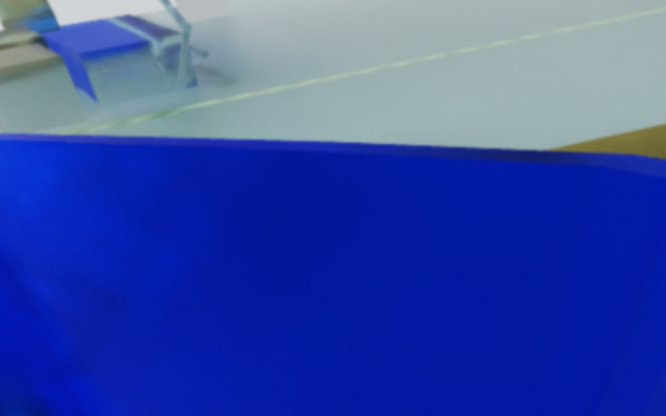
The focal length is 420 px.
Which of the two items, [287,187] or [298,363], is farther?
[298,363]

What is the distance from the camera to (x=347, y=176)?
153 mm

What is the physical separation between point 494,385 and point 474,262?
63 mm

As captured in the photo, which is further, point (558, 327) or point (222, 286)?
point (222, 286)

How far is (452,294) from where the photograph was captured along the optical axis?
0.167 meters

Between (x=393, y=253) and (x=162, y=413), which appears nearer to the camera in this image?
(x=393, y=253)

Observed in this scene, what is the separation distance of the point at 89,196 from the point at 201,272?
0.074 m

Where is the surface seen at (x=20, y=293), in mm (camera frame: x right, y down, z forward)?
(-252, 70, 316)

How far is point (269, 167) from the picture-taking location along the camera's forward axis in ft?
0.533

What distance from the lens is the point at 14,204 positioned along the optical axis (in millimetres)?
248

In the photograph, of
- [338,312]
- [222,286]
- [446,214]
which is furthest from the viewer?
[222,286]

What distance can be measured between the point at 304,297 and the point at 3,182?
202 mm

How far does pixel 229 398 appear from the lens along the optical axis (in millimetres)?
284

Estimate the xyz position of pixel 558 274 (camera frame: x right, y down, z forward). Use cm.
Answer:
(7.0, 2.1, 14.7)

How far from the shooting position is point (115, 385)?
0.355 m

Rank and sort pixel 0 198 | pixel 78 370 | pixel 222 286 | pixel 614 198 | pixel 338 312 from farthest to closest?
pixel 78 370 → pixel 0 198 → pixel 222 286 → pixel 338 312 → pixel 614 198

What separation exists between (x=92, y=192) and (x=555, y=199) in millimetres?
208

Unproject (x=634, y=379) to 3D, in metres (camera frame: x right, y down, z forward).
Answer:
(0.089, 0.051, 0.144)

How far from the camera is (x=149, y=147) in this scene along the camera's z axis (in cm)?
17.9

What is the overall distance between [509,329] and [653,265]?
0.053 m

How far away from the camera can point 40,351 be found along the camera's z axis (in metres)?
0.358

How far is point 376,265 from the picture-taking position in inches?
6.79

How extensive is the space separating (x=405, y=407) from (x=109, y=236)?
0.594ft
